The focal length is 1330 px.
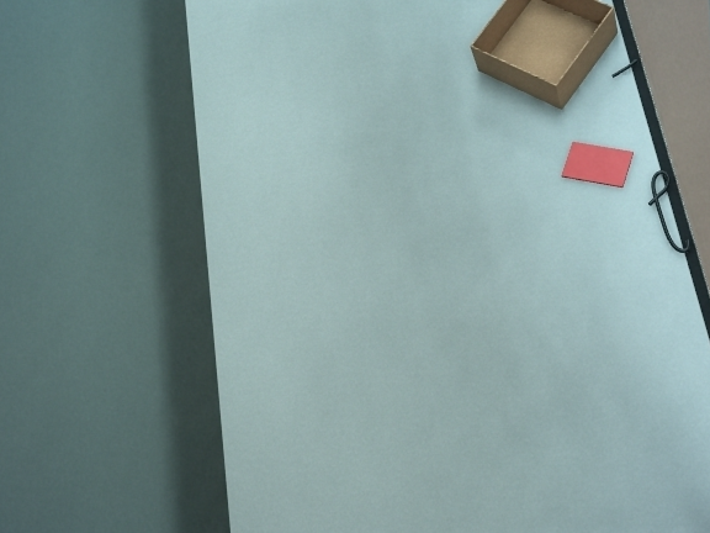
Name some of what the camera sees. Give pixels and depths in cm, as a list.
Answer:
- carton [551, 30]: 221.6 cm
- flat red rectangle [583, 154]: 209.3 cm

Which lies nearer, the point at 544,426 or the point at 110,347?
the point at 544,426

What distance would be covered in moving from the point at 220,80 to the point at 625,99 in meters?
0.72

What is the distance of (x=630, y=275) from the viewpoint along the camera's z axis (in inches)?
78.10

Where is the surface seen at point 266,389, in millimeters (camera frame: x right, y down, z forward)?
(-137, 190, 2065)

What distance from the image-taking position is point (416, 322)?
2.05 metres

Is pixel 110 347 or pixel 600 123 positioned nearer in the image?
pixel 600 123

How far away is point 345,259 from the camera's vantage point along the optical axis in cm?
213.0

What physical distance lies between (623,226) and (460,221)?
0.26 meters

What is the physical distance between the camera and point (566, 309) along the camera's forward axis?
6.522 feet

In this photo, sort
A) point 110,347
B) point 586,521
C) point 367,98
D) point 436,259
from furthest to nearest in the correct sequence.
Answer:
1. point 110,347
2. point 367,98
3. point 436,259
4. point 586,521

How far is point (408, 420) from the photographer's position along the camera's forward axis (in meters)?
1.98

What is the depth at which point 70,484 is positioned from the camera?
290.7 centimetres

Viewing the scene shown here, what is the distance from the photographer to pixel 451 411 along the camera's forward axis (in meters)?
1.97

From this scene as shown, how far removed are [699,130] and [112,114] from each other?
1.74 metres

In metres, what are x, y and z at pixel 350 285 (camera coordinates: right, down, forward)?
(-0.007, 0.030, 2.107)

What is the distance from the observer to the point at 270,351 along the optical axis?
2.09 meters

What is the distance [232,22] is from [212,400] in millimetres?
885
